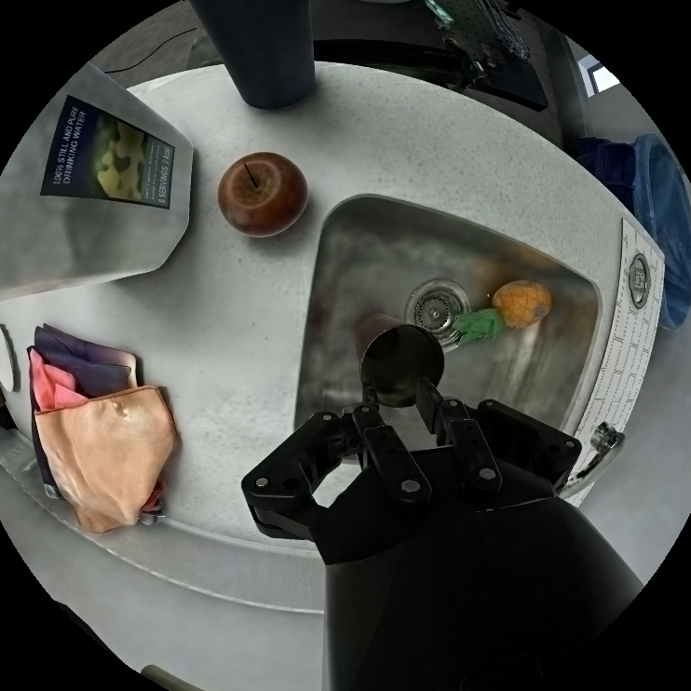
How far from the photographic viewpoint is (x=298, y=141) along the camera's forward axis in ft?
0.590

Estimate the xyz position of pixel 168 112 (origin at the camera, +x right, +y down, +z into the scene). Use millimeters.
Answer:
(-184, -245, 153)

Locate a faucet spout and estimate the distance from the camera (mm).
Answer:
(597, 466), 114 mm

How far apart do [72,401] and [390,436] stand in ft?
1.191

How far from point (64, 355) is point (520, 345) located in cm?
68.6

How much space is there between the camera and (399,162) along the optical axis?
190 millimetres

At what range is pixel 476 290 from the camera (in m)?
0.377

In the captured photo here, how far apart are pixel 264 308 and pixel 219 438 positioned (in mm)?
150

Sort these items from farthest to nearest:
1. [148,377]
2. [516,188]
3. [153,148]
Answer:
[148,377]
[516,188]
[153,148]

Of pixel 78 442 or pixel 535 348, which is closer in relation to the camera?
pixel 78 442

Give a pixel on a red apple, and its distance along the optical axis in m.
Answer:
[258,200], 0.146 m

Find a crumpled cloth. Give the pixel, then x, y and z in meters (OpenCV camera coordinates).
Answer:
(110,466), at (-0.255, 0.130, 0.185)

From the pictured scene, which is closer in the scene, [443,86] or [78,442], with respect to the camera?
[78,442]

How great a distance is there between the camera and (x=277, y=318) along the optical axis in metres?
0.222

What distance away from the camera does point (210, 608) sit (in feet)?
0.620

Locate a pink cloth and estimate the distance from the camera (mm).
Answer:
[55,383], 189 mm

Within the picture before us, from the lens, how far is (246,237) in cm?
20.1

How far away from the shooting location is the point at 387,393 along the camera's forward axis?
288 mm

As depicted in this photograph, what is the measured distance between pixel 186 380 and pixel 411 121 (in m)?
0.331

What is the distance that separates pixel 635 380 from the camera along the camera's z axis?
0.273 metres

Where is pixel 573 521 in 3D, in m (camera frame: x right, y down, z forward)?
(0.042, 0.032, 0.027)
